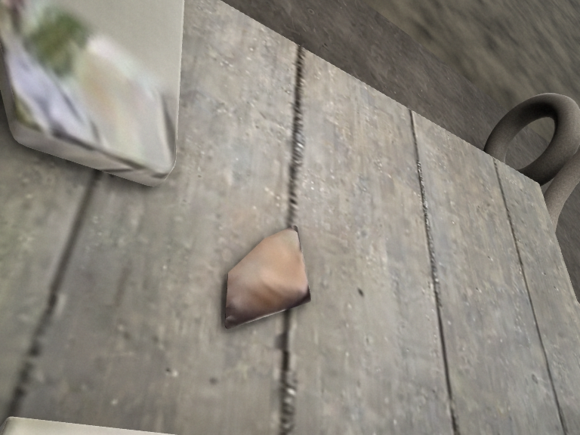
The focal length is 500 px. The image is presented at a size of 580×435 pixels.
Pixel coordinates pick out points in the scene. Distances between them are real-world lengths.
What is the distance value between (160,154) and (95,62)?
0.234 feet

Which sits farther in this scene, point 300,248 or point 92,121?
point 300,248

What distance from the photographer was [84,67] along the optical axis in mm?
300

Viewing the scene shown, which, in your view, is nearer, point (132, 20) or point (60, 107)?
point (60, 107)

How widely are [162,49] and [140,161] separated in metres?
0.10

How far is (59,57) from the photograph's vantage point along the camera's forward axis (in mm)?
294

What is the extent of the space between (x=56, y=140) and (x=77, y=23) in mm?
90

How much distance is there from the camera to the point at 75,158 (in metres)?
0.29

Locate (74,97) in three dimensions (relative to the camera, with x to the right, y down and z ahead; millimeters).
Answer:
(-124, -69, 286)

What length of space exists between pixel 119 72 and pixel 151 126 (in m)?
0.04

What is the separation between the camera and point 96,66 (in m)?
0.31

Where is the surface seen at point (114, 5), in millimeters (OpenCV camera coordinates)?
(-120, -144, 340)

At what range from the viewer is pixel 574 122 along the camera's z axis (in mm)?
1696

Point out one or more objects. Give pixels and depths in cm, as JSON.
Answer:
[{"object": "brown angular scrap", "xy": [281, 262], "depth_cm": 32.9}]

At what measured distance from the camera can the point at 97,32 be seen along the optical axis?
0.32 m

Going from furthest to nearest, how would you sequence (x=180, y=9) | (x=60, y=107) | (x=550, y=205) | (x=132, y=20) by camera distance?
(x=550, y=205)
(x=180, y=9)
(x=132, y=20)
(x=60, y=107)

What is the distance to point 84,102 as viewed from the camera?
0.946 feet

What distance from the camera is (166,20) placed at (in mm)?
363
